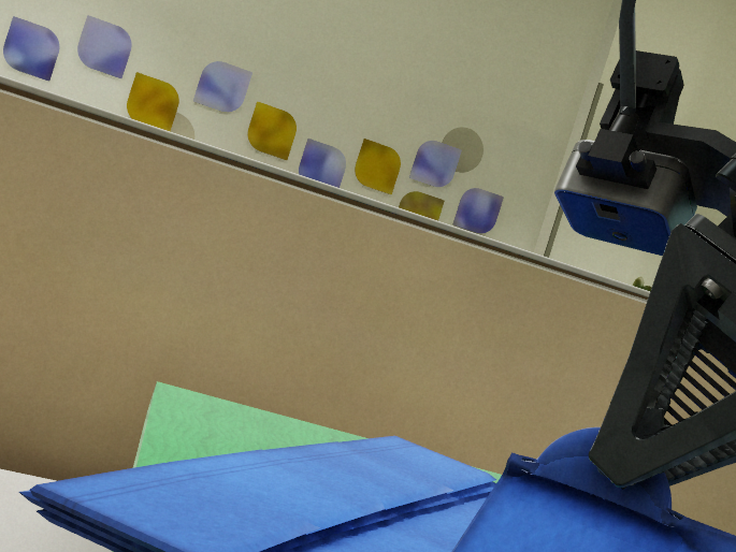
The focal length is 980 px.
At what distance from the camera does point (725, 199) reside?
361 millimetres

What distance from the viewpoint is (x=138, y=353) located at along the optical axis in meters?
0.74

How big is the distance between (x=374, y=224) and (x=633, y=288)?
0.793 feet

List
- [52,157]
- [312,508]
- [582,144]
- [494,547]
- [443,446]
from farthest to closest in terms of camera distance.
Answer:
[443,446] > [52,157] > [312,508] > [582,144] > [494,547]

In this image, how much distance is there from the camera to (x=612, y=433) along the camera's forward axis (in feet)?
1.01

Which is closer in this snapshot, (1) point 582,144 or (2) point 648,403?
(2) point 648,403

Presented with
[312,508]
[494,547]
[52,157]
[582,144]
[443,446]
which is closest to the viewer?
[494,547]

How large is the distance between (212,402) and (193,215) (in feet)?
0.56

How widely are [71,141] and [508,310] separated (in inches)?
14.50

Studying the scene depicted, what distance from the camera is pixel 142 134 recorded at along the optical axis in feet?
2.37

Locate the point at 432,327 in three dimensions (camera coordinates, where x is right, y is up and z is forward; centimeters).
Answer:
(5.3, -4.2, 80.0)

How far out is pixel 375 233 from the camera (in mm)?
778

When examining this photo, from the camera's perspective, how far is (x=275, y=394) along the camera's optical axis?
772mm

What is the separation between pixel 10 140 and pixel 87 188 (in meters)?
0.06

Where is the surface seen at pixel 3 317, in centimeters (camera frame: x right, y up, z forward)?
(-25.9, -2.9, 71.4)

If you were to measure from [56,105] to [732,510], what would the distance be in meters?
0.68

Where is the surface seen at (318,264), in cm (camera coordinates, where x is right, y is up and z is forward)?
(-3.8, 0.9, 76.9)

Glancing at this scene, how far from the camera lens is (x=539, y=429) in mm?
836

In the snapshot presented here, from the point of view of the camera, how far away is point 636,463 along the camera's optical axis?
302 mm

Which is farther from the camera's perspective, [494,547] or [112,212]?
[112,212]

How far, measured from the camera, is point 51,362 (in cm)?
72.6

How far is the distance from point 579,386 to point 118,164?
0.42m
